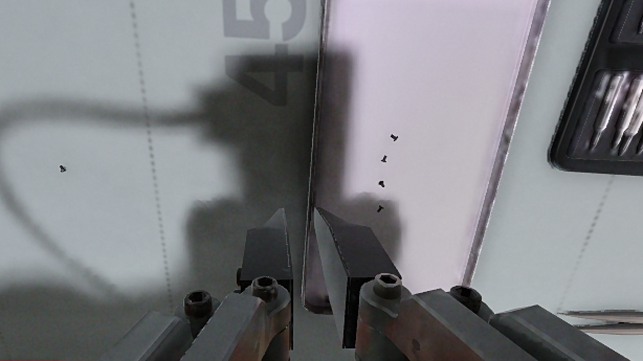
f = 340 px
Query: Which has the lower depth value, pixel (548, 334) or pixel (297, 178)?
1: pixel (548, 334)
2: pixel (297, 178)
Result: 1
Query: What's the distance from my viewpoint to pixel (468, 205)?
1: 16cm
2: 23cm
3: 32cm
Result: 1
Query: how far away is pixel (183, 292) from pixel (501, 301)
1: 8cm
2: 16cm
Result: 2
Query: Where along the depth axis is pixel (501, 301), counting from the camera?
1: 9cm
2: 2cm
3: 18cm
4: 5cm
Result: 3
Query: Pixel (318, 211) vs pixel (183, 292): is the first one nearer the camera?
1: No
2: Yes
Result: 2
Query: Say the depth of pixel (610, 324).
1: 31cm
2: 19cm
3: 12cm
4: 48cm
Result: 2
